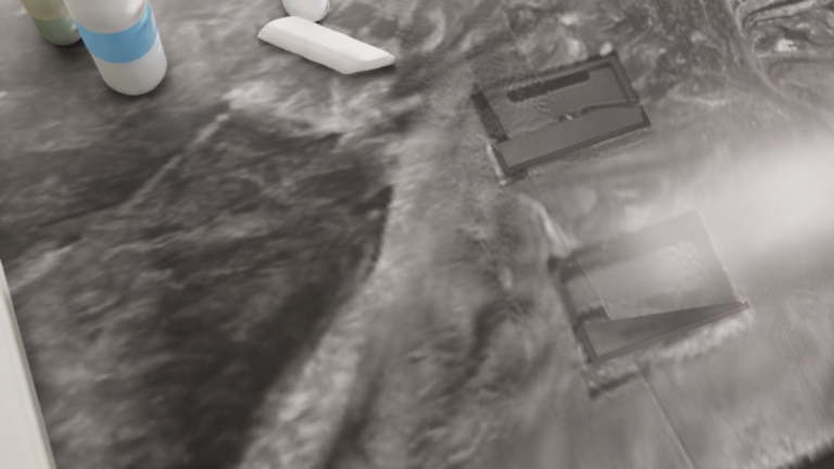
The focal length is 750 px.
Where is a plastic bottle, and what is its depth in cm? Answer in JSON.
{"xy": [117, 59], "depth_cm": 83.5}
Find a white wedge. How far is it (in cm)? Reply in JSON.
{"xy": [308, 36], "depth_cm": 96.0}
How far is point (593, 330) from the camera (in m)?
0.934
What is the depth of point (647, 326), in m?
0.946
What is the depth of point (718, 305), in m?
0.969
